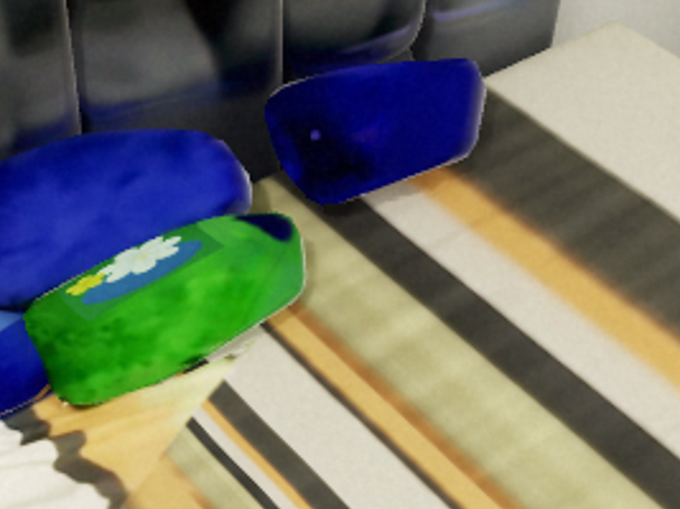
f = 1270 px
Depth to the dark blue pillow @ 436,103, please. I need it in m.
~1.69 m.
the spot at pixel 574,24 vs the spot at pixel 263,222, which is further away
The spot at pixel 574,24.
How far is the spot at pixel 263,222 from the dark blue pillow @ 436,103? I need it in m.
~0.32 m.
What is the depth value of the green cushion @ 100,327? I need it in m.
~1.41 m.
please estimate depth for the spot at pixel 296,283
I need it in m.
~1.50 m.
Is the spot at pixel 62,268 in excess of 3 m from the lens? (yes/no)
No.
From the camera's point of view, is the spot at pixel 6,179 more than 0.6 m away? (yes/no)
Yes.
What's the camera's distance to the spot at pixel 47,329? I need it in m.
~1.41 m.
